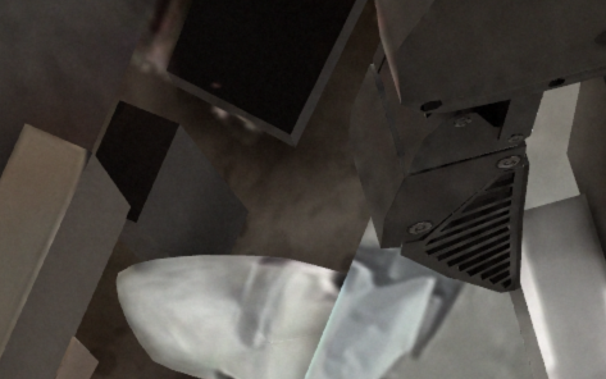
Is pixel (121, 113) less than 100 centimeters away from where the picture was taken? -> Yes.
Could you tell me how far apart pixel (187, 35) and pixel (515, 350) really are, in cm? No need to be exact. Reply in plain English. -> Close to 15 centimeters.
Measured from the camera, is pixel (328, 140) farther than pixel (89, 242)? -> Yes.
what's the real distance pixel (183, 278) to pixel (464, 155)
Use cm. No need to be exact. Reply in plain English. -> 19 centimeters
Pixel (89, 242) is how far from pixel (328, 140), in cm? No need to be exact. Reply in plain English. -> 15 centimeters
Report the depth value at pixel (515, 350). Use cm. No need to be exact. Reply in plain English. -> It's 72 centimeters away.
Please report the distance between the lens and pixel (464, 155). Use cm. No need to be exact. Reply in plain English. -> That's 57 centimeters.
